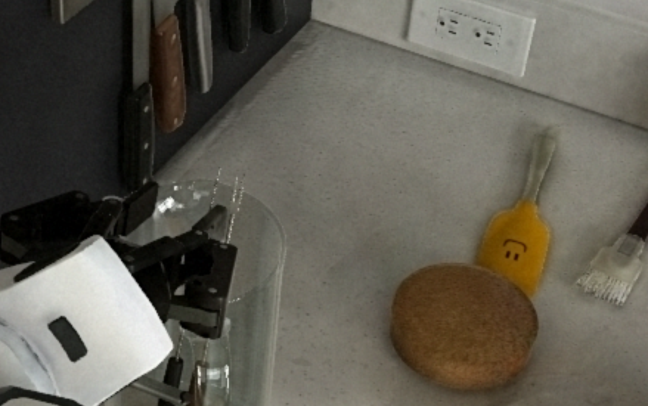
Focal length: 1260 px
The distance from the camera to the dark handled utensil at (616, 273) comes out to 1081mm.
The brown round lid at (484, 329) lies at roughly 987mm from the camera.
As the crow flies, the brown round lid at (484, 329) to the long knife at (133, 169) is 320mm.
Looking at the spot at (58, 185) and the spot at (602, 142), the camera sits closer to the spot at (58, 185).
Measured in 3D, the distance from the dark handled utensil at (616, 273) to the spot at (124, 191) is 428mm.
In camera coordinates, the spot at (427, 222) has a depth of 1127mm.
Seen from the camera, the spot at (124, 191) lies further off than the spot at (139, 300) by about 548mm.
